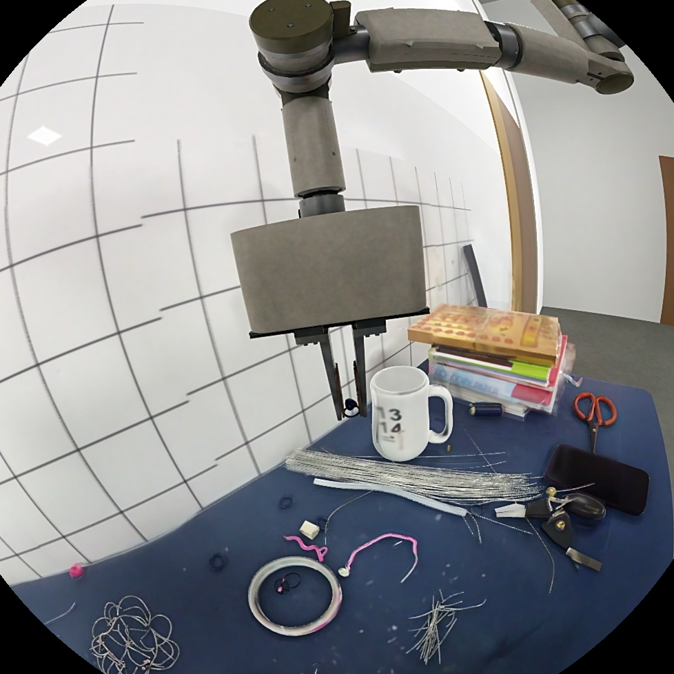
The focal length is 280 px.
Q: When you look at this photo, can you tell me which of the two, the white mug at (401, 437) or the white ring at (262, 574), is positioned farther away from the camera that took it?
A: The white mug
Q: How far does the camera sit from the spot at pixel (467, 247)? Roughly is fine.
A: 31 in
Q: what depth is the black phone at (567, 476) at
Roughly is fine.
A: 9 in
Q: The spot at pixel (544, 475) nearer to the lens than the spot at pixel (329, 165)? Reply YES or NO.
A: NO
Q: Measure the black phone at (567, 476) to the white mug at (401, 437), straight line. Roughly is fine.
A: 9 in
